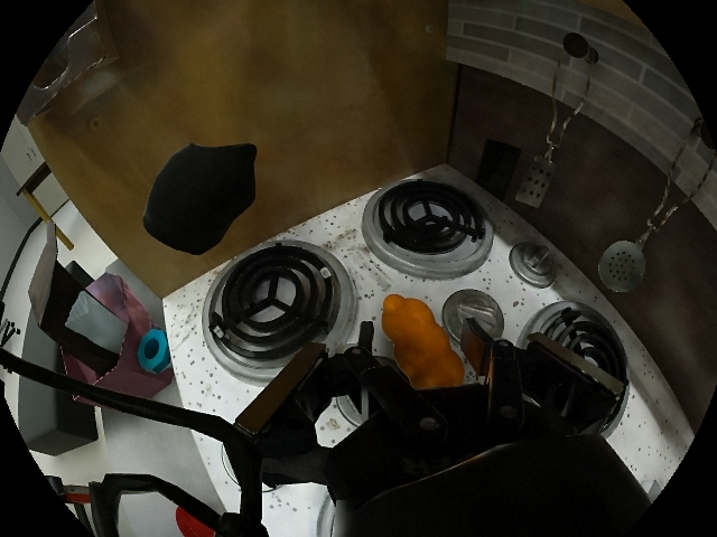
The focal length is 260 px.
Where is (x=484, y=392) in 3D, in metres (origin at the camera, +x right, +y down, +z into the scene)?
(0.047, 0.046, 0.081)

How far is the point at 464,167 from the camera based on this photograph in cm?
29.7

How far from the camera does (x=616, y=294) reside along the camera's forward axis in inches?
6.70

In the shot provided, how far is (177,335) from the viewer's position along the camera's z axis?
0.631 ft

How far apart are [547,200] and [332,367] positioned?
0.259 meters

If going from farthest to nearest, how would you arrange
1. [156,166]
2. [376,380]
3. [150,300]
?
1. [150,300]
2. [156,166]
3. [376,380]

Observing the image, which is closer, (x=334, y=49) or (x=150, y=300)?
(x=334, y=49)

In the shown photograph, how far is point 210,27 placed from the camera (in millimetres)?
93

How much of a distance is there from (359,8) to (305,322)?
0.248 metres

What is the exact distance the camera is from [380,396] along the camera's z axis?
0.079m

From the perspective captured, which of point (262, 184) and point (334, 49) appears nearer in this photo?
point (334, 49)

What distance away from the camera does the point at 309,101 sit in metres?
0.175

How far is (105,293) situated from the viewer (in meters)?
0.664

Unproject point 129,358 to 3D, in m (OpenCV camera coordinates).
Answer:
(-0.651, 0.256, 0.502)

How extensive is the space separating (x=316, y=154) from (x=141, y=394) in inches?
37.76

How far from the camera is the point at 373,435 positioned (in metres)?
0.066

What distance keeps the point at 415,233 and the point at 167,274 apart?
0.237 m
